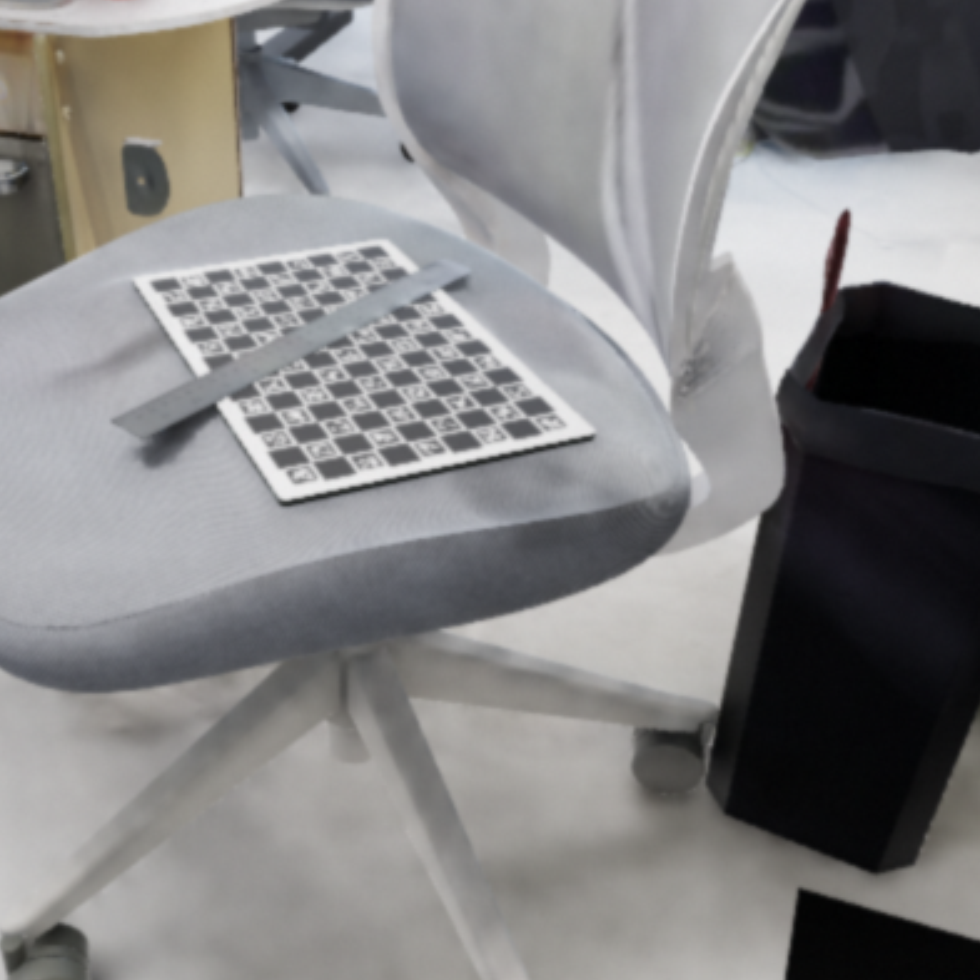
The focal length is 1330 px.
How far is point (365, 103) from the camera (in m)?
2.234
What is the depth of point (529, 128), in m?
0.908
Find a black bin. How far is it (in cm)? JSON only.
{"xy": [933, 435], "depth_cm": 86.1}
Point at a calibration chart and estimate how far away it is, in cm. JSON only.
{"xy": [387, 387], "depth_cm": 82.3}
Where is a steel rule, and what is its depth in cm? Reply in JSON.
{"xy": [158, 410], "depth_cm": 79.4}
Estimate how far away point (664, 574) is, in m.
1.393
